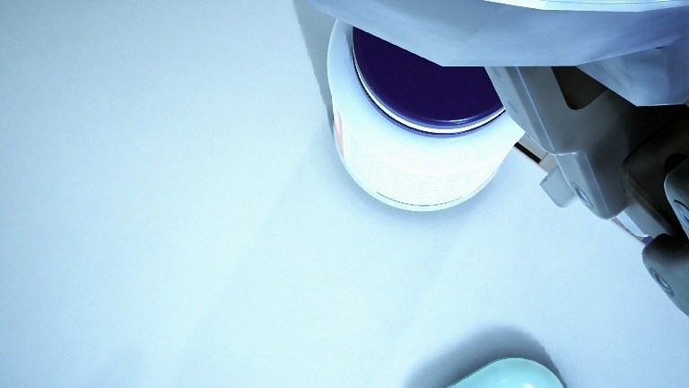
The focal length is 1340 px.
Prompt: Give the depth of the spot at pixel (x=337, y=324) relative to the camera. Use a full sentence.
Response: Relative to the camera, the spot at pixel (x=337, y=324) sits at a depth of 15 in.

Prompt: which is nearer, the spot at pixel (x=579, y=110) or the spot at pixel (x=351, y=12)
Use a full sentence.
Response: Measured from the camera, the closer of the spot at pixel (x=579, y=110) and the spot at pixel (x=351, y=12) is the spot at pixel (x=351, y=12).

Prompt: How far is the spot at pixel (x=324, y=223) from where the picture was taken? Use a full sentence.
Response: Relative to the camera, the spot at pixel (x=324, y=223) sits at a depth of 15 in.

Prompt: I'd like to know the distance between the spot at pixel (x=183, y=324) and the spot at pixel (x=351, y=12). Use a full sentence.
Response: The Euclidean distance from the spot at pixel (x=183, y=324) to the spot at pixel (x=351, y=12) measures 10 in.

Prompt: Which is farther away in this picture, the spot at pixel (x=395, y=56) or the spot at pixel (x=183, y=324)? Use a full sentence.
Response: For the spot at pixel (x=395, y=56) versus the spot at pixel (x=183, y=324), the deeper object is the spot at pixel (x=183, y=324).

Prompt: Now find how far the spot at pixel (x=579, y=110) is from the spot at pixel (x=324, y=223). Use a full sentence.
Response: Taking depth into account, the spot at pixel (x=324, y=223) and the spot at pixel (x=579, y=110) are 8 in apart.

